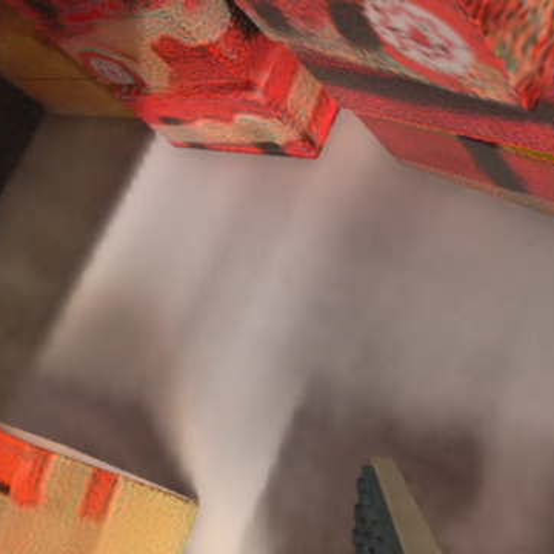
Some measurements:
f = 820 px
The gap from the gripper tips to the spot at pixel [343, 90] is around 21.1 cm.
The gap from the gripper tips to the spot at pixel [323, 77] is around 21.1 cm.
